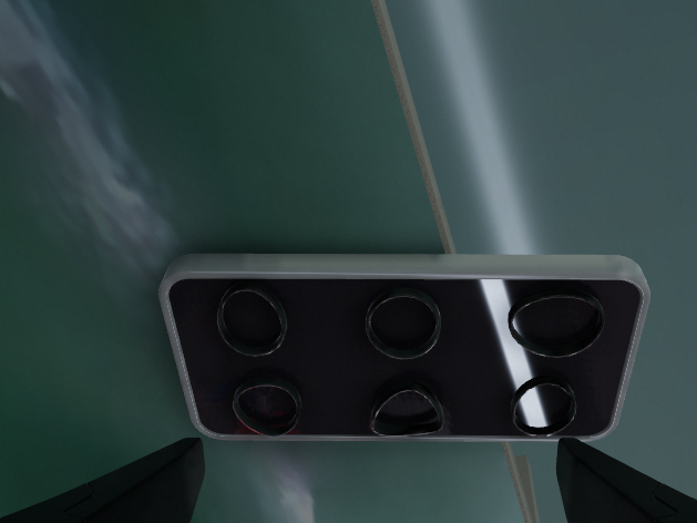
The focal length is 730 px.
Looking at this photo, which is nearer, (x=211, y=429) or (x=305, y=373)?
(x=305, y=373)

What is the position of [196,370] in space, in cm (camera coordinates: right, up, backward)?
(-5.3, -3.9, -26.4)

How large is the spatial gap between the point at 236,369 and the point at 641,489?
15.8cm

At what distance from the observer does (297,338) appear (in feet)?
0.824

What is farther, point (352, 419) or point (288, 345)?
point (352, 419)

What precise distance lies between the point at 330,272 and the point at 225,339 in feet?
0.149

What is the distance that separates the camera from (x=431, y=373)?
257 millimetres

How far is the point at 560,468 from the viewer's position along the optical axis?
0.172 metres

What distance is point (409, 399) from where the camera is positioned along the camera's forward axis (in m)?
0.266

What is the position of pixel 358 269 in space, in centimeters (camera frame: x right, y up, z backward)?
(0.3, -0.3, -23.2)

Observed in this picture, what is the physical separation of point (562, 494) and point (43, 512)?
0.362 ft

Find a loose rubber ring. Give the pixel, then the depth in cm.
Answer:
[416,295], 23.2 cm

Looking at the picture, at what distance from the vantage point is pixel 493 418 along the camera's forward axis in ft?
0.885

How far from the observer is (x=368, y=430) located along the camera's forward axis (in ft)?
0.912

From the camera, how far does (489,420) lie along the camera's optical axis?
0.271 metres

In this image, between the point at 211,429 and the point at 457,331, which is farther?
the point at 211,429

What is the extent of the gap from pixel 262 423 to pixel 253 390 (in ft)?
0.060

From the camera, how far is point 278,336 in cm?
25.1
